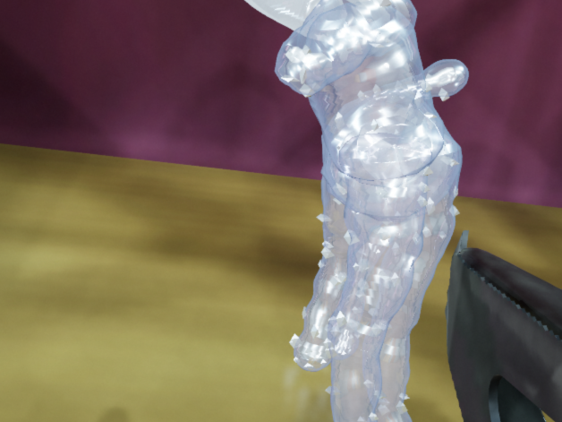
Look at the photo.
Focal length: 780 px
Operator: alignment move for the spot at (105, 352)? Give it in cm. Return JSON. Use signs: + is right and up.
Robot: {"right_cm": -2.9, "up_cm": -7.0}
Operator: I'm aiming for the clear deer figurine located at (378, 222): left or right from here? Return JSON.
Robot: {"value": "right"}
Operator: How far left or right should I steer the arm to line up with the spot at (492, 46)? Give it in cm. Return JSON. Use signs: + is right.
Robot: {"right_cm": 12.4}
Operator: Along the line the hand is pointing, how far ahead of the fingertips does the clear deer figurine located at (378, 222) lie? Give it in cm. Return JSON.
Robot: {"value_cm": 3.6}
